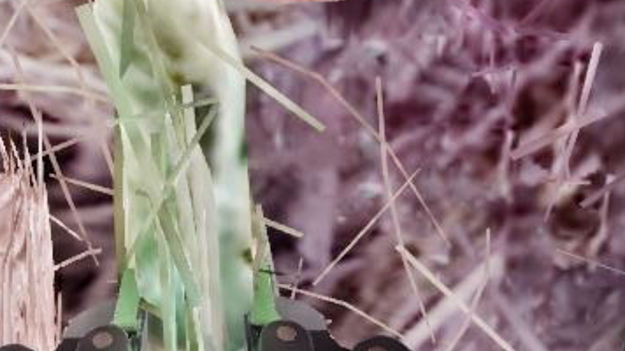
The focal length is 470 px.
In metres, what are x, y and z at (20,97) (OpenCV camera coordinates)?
(-0.100, -0.026, 0.141)

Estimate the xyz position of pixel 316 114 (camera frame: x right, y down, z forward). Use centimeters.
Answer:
(0.0, -2.2, 16.8)

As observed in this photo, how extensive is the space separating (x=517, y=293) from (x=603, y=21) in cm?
10.3

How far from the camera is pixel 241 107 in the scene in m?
0.106

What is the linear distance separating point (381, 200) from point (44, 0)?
0.136m

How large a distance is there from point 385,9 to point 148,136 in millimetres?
94

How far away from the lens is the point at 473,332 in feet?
0.721

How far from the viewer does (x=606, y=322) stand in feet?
0.752

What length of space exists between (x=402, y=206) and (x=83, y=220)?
11.7 cm

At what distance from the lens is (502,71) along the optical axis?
0.174 m

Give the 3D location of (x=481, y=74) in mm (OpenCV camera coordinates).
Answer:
(53, -35, 173)

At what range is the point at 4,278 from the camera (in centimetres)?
13.3

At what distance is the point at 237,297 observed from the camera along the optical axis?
120mm

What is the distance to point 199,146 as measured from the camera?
10.0 cm

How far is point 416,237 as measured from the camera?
0.645ft

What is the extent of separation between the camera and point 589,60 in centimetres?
18.1
